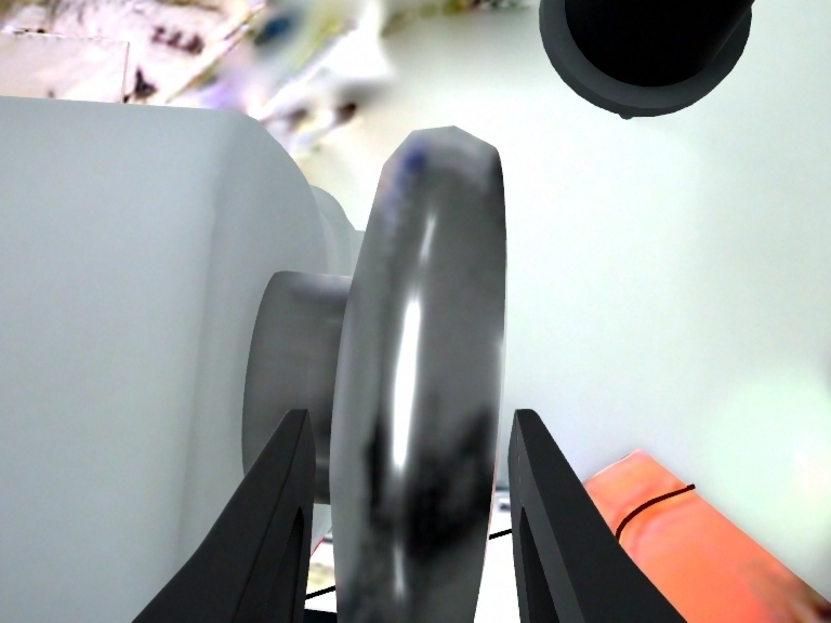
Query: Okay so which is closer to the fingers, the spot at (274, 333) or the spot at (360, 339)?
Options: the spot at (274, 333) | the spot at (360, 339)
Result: the spot at (360, 339)
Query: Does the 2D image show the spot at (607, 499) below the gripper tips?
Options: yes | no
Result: yes
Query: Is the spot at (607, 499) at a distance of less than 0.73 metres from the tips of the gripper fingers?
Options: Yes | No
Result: Yes
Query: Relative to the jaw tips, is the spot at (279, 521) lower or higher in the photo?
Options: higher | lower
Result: lower
